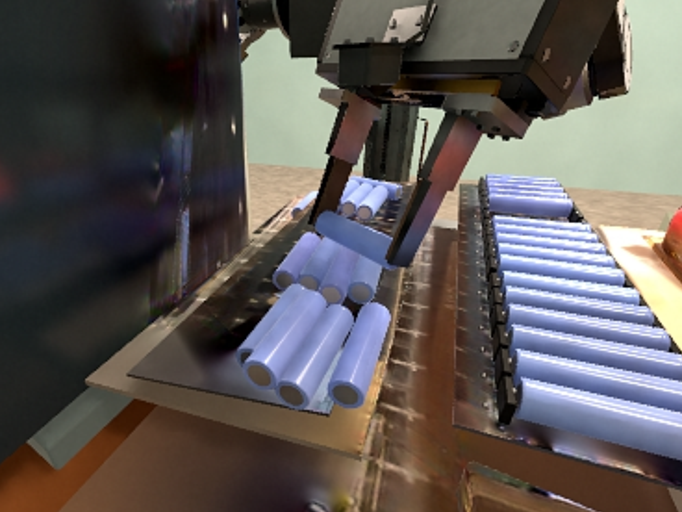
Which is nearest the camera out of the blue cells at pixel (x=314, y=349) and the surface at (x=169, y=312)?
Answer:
The blue cells at pixel (x=314, y=349)
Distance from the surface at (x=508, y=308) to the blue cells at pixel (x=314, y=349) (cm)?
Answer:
11.2cm
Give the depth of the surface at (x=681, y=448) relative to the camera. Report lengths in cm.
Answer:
15.7cm
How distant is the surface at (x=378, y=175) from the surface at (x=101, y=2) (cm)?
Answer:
119.2cm
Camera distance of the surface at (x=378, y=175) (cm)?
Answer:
135.3cm
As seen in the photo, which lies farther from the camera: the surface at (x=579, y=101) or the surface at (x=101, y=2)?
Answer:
The surface at (x=579, y=101)
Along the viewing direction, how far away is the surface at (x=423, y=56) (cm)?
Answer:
20.9cm
